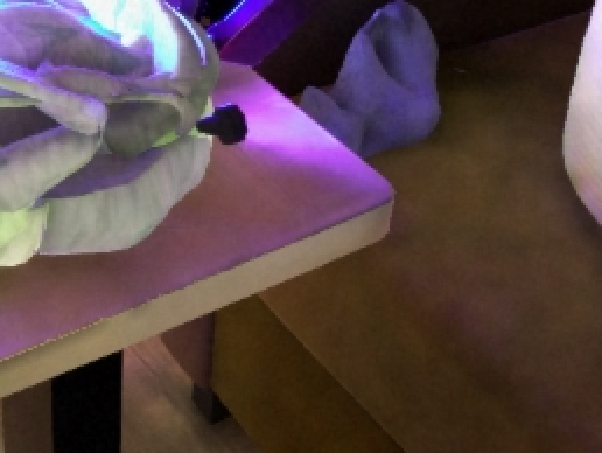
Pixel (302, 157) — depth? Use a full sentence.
Looking through the camera, pixel (302, 157) is about 0.596 meters away.
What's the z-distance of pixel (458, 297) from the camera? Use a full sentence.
From where the picture was taken, pixel (458, 297) is about 0.971 meters away.
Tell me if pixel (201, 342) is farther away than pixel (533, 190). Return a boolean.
true
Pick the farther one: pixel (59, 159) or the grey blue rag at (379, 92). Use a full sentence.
Seen from the camera, of pixel (59, 159) and the grey blue rag at (379, 92) the further one is the grey blue rag at (379, 92).
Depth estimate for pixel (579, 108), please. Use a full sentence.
The depth of pixel (579, 108) is 0.985 meters.
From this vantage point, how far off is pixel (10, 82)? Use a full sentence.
From the viewpoint of this photo, pixel (10, 82) is 0.428 meters away.
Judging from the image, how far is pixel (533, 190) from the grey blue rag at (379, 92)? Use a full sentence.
The distance from pixel (533, 190) to the grey blue rag at (379, 92) is 0.145 meters.
